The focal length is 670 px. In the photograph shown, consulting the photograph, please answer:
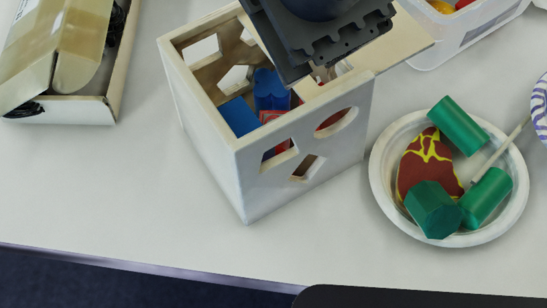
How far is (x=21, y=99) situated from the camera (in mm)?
631

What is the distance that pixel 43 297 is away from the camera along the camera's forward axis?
4.586 ft

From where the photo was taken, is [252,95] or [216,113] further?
[252,95]

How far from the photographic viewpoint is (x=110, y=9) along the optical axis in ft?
2.14

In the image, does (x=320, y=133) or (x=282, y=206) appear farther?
(x=282, y=206)

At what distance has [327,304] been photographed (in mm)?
447

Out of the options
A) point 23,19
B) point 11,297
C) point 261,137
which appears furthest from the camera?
point 11,297

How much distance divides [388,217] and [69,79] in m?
0.32

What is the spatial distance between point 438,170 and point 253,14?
29.4 cm

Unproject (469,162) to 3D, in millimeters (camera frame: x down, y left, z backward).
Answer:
(9, -195, -666)

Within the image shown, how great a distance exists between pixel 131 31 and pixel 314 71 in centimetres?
22.9

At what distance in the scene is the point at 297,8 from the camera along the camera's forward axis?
41.0 centimetres

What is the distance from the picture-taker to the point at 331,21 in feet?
1.40

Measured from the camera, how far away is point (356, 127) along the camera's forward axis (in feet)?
1.99

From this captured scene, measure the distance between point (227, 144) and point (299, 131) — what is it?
0.07m

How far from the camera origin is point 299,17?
422 millimetres

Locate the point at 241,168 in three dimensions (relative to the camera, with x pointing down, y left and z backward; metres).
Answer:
(0.012, 0.026, -0.548)
